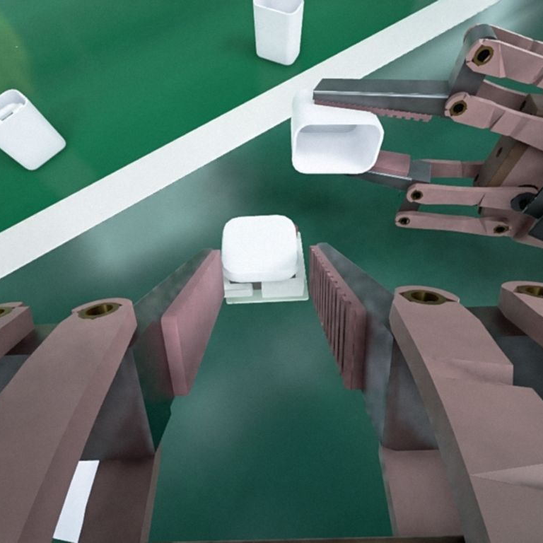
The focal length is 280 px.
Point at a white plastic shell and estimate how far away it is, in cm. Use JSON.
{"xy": [322, 131], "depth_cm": 17.9}
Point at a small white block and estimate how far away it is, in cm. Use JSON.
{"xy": [269, 259], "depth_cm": 10.9}
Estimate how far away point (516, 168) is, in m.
0.13
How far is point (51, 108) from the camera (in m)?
0.28
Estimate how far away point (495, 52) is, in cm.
10.5
